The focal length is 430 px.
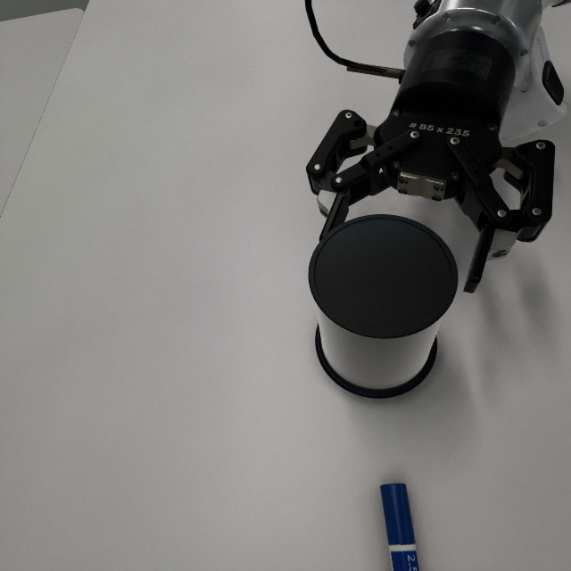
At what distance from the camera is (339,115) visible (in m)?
0.305

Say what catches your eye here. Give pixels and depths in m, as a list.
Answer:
- pen holder [387,307]: 0.233 m

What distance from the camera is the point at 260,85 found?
51.8cm

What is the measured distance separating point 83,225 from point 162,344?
0.174 metres

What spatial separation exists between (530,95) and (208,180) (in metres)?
0.294

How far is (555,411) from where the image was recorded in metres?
0.287

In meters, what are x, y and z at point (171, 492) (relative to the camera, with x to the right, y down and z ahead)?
(-0.078, 0.143, 0.295)

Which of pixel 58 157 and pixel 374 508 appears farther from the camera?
pixel 58 157

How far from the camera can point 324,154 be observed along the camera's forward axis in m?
0.295

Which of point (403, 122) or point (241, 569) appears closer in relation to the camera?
point (241, 569)

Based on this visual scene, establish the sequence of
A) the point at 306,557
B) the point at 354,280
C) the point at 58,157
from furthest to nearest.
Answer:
the point at 58,157, the point at 306,557, the point at 354,280

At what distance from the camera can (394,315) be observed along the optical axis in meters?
0.230

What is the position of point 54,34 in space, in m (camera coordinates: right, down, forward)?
(-0.354, -0.386, 0.658)

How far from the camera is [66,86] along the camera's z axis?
57.7cm

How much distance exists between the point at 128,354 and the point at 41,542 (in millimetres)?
138

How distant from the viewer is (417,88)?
28.0cm

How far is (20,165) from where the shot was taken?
1.654ft

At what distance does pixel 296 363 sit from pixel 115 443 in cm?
14.7
